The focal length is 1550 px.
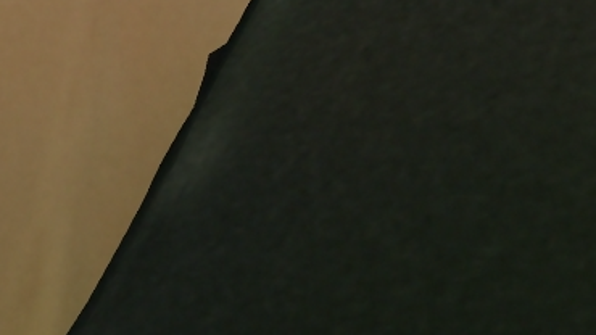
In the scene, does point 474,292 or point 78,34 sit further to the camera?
point 78,34

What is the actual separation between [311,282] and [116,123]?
12.3 cm

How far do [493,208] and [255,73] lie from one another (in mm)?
63

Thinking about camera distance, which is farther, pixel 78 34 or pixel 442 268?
pixel 78 34

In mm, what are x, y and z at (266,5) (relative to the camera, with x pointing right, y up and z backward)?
(-6, 29, -282)

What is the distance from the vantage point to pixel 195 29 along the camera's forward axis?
0.35 m

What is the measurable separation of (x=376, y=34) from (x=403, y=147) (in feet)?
0.10

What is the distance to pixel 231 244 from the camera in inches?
9.43

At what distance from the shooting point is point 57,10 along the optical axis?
0.38 meters

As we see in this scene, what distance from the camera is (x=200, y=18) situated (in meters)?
0.35

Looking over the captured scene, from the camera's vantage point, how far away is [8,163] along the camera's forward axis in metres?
0.34

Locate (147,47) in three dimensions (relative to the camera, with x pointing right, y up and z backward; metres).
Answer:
(-0.034, 0.027, -0.353)

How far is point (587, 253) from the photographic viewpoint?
0.21 meters

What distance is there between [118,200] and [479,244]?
12.2 centimetres

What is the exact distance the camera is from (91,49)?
36.1cm

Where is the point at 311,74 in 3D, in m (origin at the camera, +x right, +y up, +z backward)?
(0.002, 0.016, -0.261)

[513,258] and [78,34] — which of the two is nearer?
[513,258]

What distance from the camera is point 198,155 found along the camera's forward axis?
259 mm

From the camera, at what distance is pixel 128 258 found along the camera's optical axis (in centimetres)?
24.8
